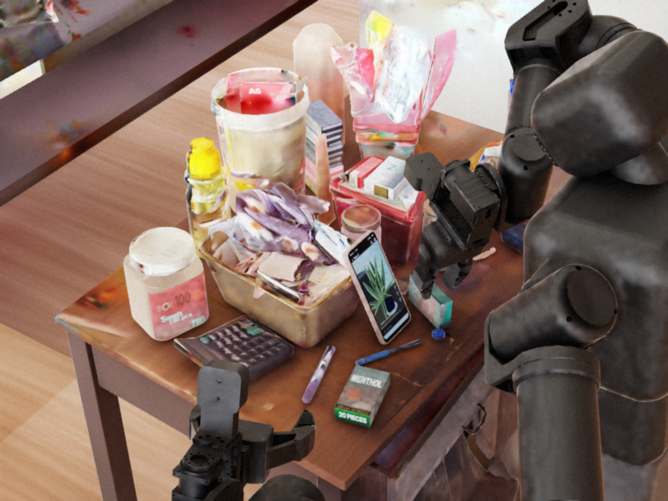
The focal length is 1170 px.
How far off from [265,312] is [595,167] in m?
0.657

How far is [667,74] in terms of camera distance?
1329 millimetres

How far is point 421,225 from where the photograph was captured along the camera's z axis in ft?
6.821

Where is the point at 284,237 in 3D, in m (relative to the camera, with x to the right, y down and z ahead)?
(-0.079, -0.022, 1.892)

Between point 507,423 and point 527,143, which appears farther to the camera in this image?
point 507,423

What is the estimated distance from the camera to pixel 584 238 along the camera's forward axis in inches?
51.52

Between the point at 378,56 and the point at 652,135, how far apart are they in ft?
2.728

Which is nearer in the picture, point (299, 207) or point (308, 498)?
point (308, 498)

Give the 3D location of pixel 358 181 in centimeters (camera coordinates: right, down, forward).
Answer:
(4.1, -11.7, 198.0)

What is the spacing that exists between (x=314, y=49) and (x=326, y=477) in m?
0.836

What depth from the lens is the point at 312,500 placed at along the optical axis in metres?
1.195

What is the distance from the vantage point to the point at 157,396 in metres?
1.870

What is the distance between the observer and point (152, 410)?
1904mm

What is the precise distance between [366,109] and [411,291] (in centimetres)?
37.4

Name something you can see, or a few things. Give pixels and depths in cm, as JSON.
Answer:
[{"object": "calculator", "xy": [255, 344], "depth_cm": 181.2}, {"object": "smartphone", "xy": [359, 263], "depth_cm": 178.8}, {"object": "tan plastic basket", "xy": [284, 317], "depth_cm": 180.0}, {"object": "candy jar", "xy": [166, 314], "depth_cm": 181.4}, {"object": "crumpled purple cloth", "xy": [263, 219], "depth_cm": 190.6}]

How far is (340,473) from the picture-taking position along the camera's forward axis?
5.334ft

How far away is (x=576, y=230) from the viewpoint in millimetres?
1316

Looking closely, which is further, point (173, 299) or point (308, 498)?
point (173, 299)
